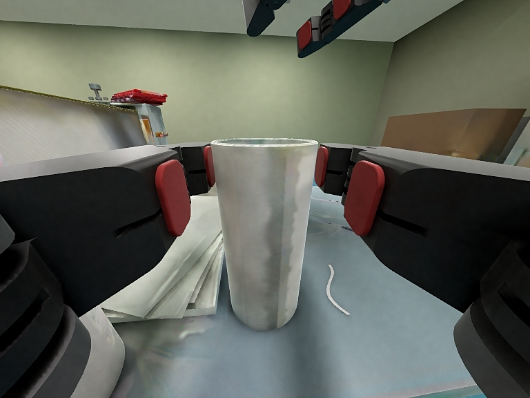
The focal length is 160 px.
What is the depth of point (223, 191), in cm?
11.3
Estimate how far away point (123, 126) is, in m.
0.335
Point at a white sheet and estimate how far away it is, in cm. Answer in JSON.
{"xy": [179, 303], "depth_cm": 15.3}
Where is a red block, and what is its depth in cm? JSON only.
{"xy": [150, 97], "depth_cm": 38.3}
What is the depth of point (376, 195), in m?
0.064
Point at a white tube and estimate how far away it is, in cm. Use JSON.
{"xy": [255, 184], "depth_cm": 9.9}
